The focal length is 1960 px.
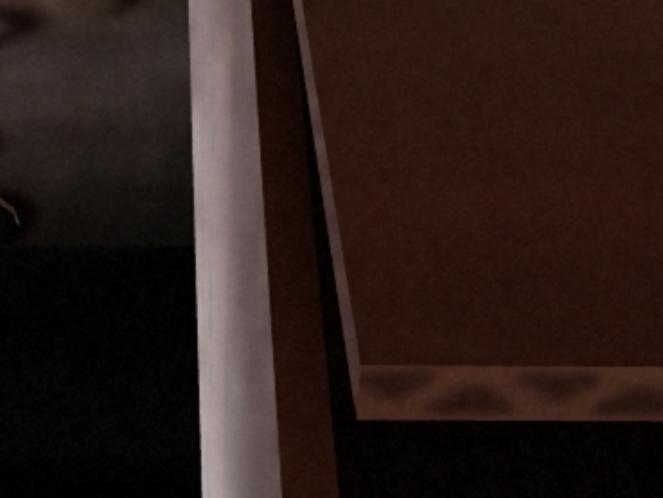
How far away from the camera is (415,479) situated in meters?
0.309

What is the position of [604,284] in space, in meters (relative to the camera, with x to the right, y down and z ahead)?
(0.012, 0.002, 0.088)

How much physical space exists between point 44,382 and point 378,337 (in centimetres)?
33.0

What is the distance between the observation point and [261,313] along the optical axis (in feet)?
0.383

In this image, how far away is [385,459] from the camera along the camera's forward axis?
312mm

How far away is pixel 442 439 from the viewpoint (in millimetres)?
316

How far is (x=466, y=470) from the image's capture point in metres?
0.311

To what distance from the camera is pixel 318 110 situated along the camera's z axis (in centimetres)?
10.1

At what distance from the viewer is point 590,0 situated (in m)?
0.114

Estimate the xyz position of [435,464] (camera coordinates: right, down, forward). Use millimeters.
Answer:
(16, 34, 312)

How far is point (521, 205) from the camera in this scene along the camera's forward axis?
9.3 cm

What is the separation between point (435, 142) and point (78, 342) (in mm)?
320

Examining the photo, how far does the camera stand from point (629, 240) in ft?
0.299

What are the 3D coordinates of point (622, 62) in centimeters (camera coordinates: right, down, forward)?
(1.6, -1.0, 10.7)
